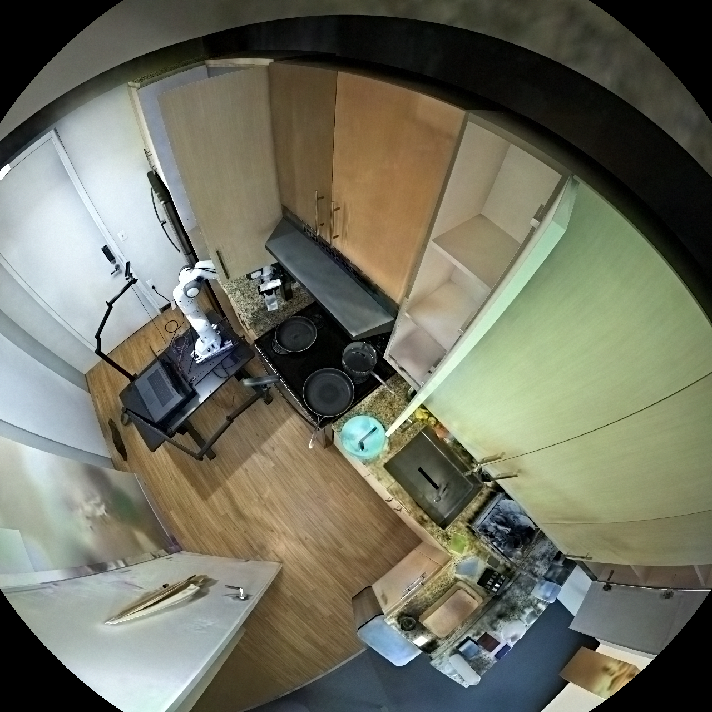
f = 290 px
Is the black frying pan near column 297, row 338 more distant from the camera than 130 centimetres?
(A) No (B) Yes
(B)
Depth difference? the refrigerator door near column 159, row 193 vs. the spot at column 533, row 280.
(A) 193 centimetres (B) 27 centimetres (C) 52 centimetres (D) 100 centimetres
(D)
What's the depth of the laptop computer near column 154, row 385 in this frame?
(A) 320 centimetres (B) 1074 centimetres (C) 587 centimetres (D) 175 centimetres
(D)
